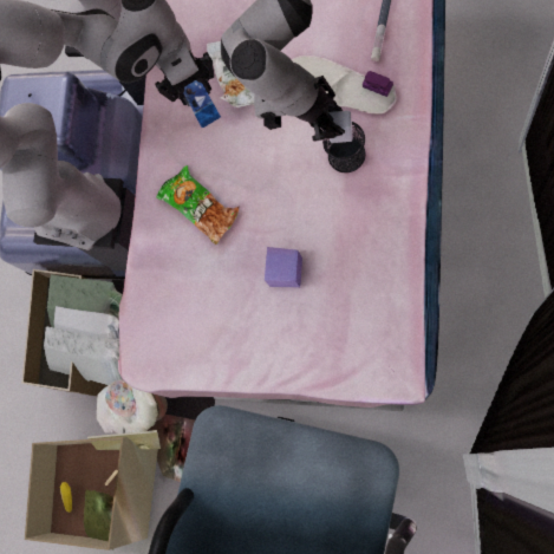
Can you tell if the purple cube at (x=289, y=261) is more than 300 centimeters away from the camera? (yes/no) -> No.
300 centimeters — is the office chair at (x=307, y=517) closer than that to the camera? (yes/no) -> Yes.
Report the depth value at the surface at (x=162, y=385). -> Roughly 180 centimeters.
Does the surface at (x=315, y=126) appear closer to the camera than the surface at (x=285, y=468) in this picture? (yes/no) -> Yes.
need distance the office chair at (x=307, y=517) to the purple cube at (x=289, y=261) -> Roughly 66 centimeters.
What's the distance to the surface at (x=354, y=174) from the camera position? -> Roughly 183 centimeters.
